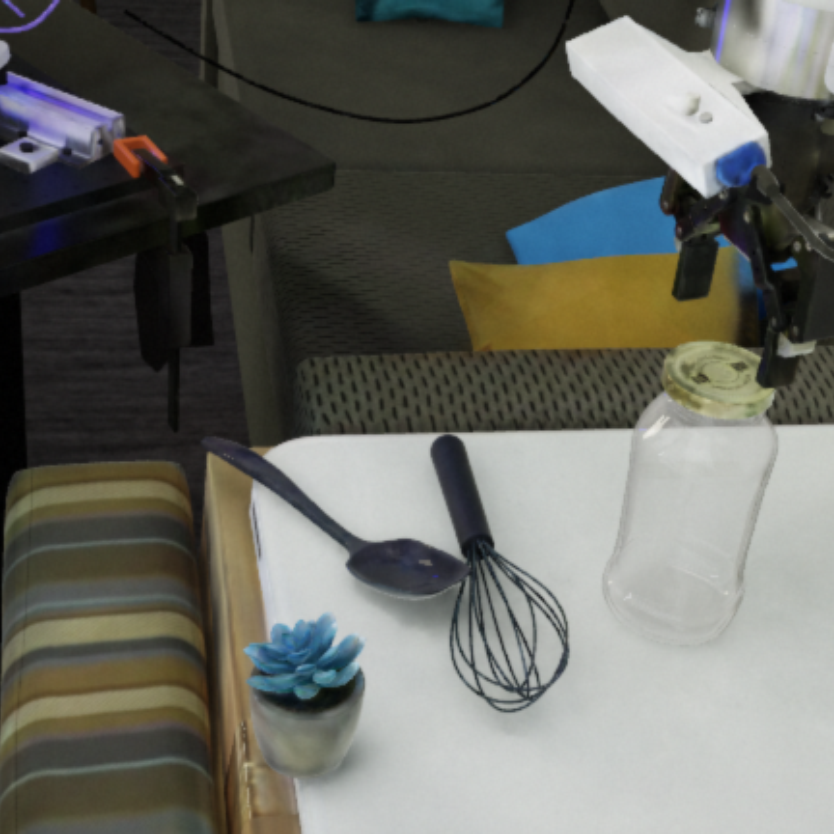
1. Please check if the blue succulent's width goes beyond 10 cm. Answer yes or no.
No
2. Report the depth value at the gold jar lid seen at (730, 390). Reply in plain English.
The depth at the gold jar lid seen at (730, 390) is 100.1 cm.
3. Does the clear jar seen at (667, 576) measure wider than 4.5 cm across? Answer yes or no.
Yes
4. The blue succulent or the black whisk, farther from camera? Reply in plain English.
Ranking the blue succulent and the black whisk by depth, the farther comes out as the black whisk.
